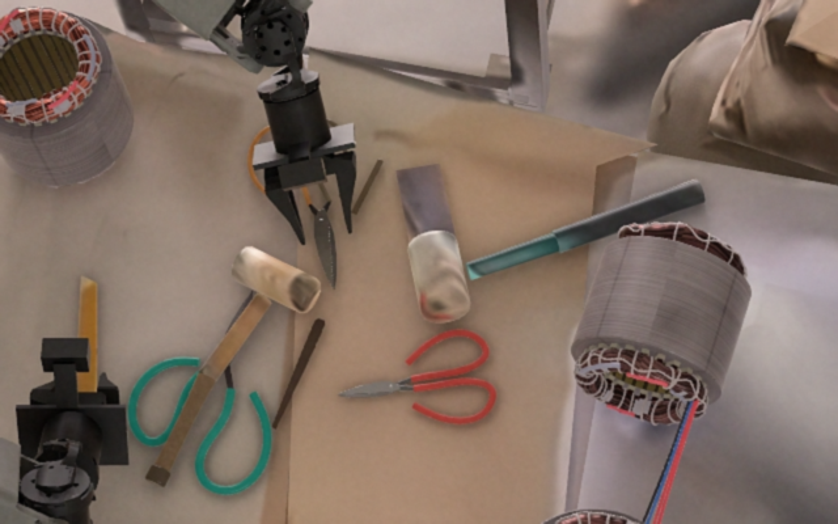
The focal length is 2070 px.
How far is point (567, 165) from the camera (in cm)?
210.8
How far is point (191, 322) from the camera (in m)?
2.07
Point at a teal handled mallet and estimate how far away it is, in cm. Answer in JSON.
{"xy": [551, 245], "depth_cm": 204.8}
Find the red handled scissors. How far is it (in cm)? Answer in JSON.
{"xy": [384, 388], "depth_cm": 201.9}
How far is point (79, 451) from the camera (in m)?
1.88
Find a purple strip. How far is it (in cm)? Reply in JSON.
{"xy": [424, 212], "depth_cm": 209.6}
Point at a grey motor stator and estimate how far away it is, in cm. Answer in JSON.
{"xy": [76, 138], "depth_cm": 204.4}
